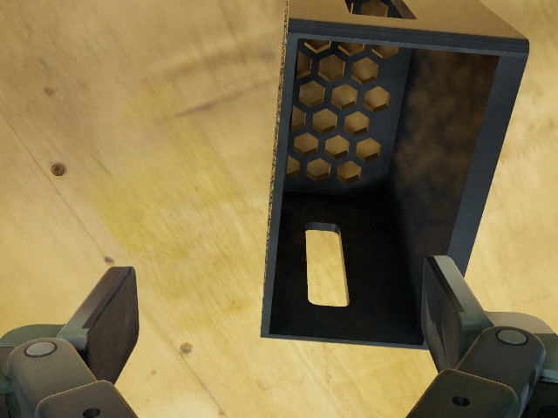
- direct distance point (382,72)–the black basket near (440,91) (centimeters): 7.3
- point (277,389) depth (centimeters): 46.0
- point (485,78) z distance from camera (centimeters): 20.8
- 3D dist point (218,315) to point (277,389) (centimeters): 8.2
